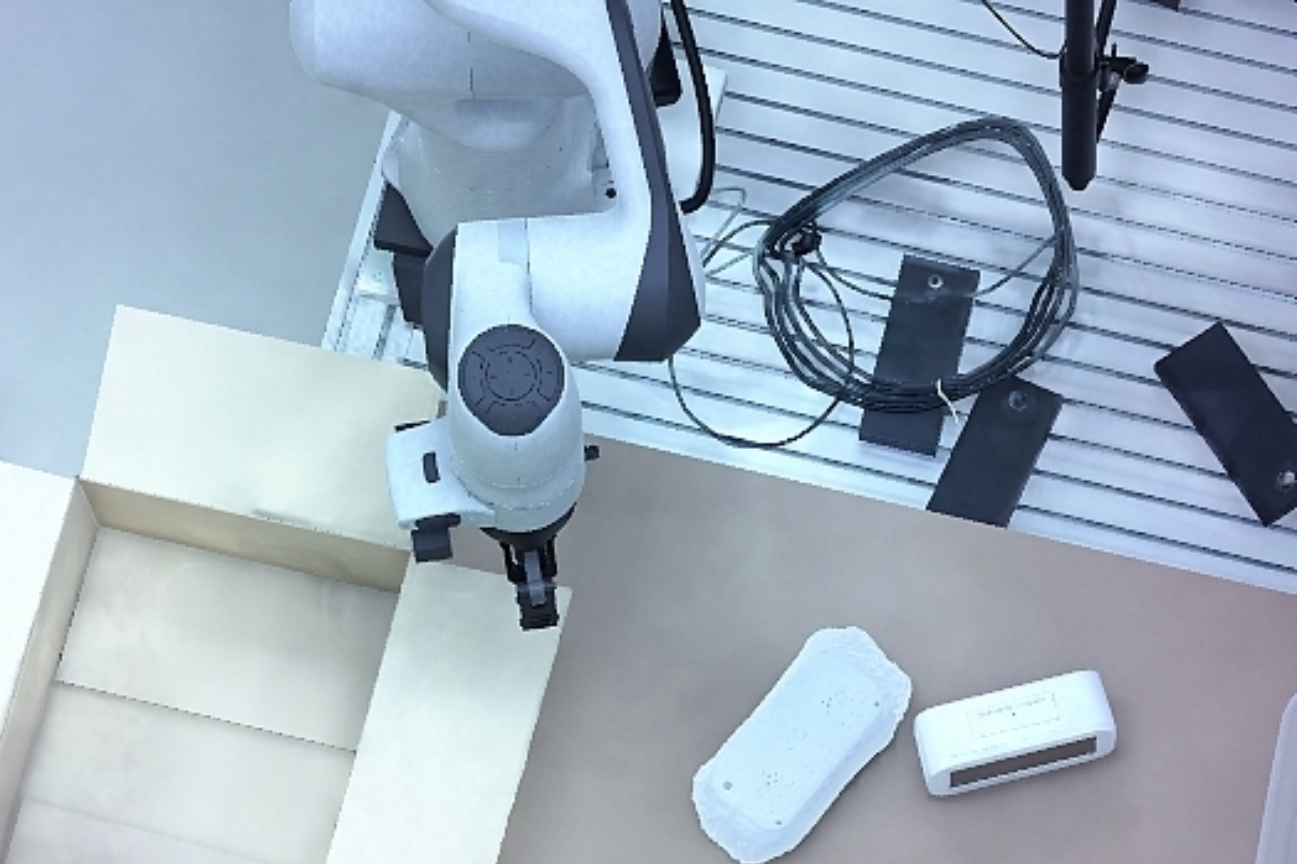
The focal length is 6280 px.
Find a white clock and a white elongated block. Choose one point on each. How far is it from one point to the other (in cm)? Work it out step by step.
White clock: pixel (1011, 741), depth: about 446.3 cm
White elongated block: pixel (756, 823), depth: about 447.6 cm
Gap in the image plane: about 19.0 cm
Depth gap = 447.6 - 446.3 = 1.3 cm
Distance = sqrt(gap in the image plane^2 + depth gap^2) = sqrt(19.0^2 + 1.3^2) = 19.0 cm
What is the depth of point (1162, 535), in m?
4.733
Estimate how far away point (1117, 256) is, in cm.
480.7
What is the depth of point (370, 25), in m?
4.314
